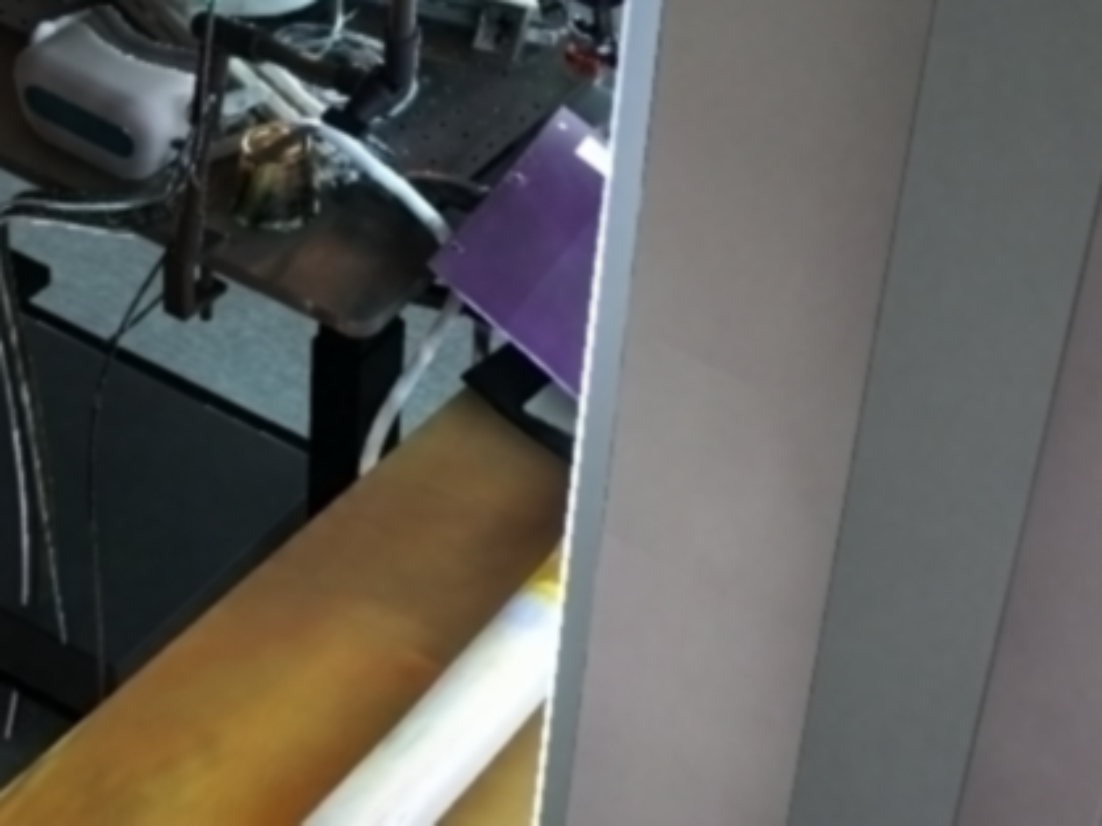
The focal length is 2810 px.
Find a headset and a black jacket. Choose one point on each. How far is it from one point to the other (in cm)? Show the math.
Headset: at (148, 103), depth: about 231.4 cm
Black jacket: at (519, 374), depth: about 235.6 cm
Difference across the image: about 37.7 cm
Depth difference = 235.6 - 231.4 = 4.2 cm
Total distance = sqrt(difference across the image^2 + depth difference^2) = sqrt(37.7^2 + 4.2^2) = 37.9 cm
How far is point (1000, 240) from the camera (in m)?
1.09
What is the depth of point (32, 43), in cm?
237.3
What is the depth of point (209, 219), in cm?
233.4
